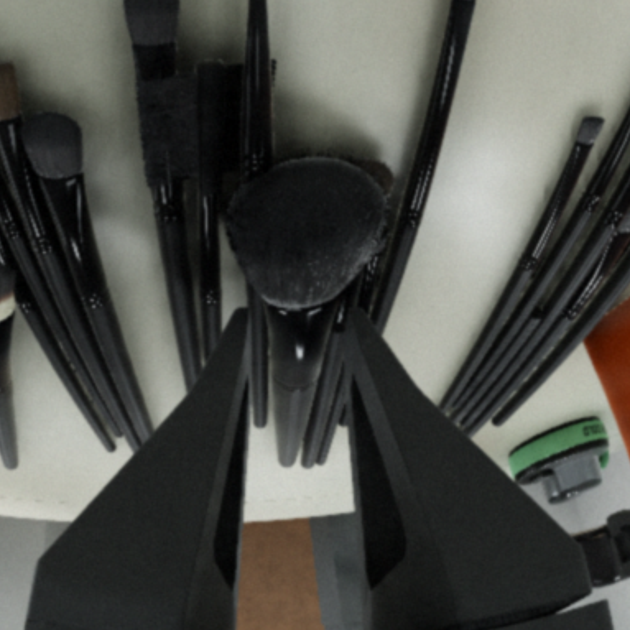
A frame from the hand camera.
depth from camera for the black makeup brush at <262, 138>
Use metres.
~0.083 m
Find the distance between pixel <602, 183> and the thin black angled brush at <30, 311>. Use metres.
~0.154 m
Does the camera see the black powder brush at <280, 237> at a greater distance than the thin black angled brush at <30, 311>? Yes or no?
No
Could you work out the distance between the black makeup brush at <262, 138> and the black powder brush at <280, 237>, in metres?
~0.018 m
Let me know how far beyond pixel <226, 369> pixel <532, 428> sits along the viewing direction. Use metres.
~0.202 m
